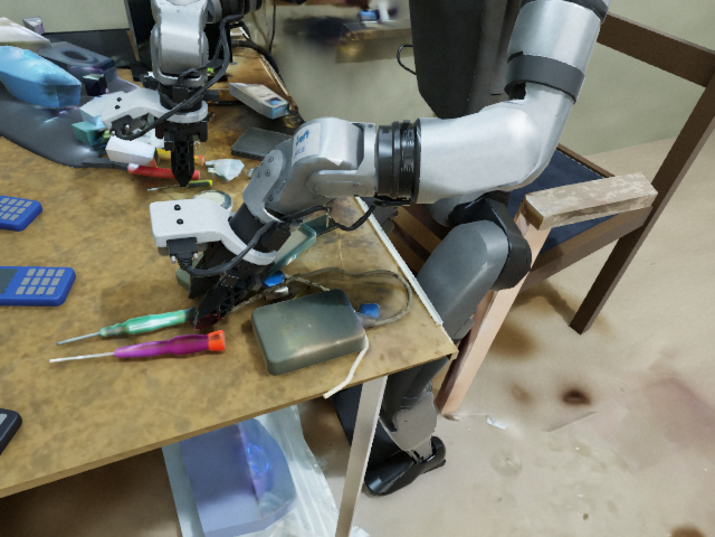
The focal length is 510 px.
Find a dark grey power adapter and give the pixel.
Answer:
(297,332)

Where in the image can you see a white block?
(124, 148)

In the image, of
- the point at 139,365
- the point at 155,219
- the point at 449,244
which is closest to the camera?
the point at 155,219

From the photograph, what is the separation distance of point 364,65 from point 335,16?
176 mm

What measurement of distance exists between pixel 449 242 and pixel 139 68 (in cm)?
68.0

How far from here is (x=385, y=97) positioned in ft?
5.30

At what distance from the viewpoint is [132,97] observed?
601 millimetres

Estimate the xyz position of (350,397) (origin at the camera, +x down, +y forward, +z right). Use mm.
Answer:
(320, 1252, -18)

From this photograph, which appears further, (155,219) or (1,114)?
(1,114)

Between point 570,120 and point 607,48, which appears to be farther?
point 570,120

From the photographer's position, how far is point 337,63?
4.817 feet

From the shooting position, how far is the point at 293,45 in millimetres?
1378

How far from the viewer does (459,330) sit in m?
0.72

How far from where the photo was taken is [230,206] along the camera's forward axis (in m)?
0.66

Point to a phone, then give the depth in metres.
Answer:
(53, 282), 0.542 metres

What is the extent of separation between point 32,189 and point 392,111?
120.2 cm

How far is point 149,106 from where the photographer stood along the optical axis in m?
0.59

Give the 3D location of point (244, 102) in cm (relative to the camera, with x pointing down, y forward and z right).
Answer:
(-28.2, 86.0, -19.3)

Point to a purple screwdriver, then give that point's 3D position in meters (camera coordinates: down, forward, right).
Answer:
[187, 342], at (0.073, 0.494, -0.166)

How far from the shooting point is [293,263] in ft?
2.01

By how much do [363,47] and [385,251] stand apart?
3.389 feet
